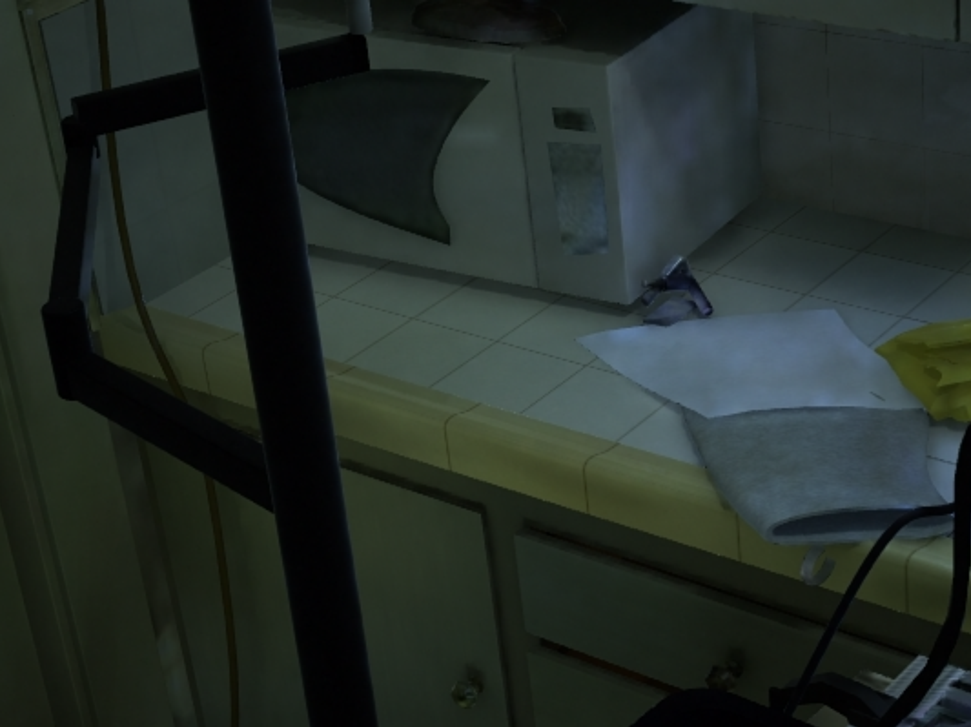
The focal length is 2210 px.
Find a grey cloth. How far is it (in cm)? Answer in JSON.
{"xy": [882, 463], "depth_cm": 184.6}
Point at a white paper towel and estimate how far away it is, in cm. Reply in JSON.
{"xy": [822, 361], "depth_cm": 203.5}
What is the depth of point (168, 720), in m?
2.486
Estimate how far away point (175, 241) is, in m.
2.340
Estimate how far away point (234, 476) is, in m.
1.103
